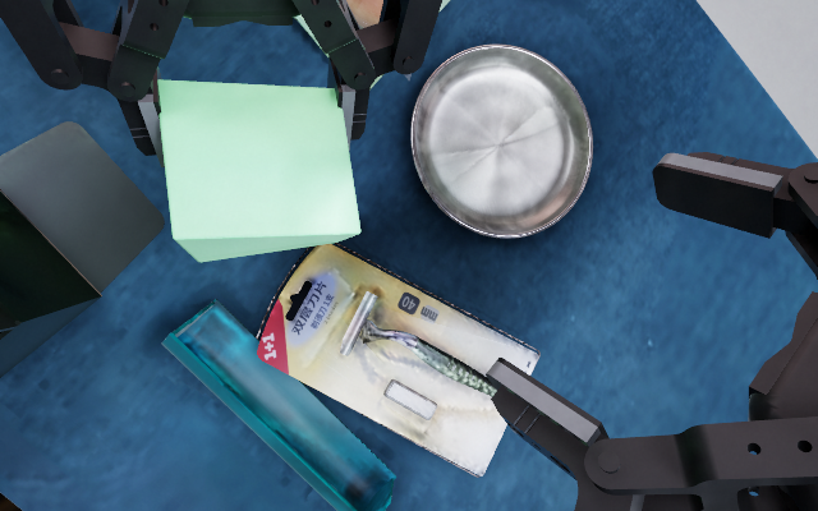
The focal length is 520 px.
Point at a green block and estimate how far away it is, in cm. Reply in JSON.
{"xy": [284, 148], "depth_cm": 20.2}
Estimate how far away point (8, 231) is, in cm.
29.2
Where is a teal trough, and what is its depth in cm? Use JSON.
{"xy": [284, 404], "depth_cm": 34.8}
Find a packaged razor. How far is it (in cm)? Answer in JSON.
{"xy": [441, 394], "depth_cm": 36.5}
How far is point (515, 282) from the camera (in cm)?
38.9
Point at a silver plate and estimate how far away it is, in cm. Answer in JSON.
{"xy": [481, 118], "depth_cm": 38.3}
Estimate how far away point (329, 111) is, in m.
0.209
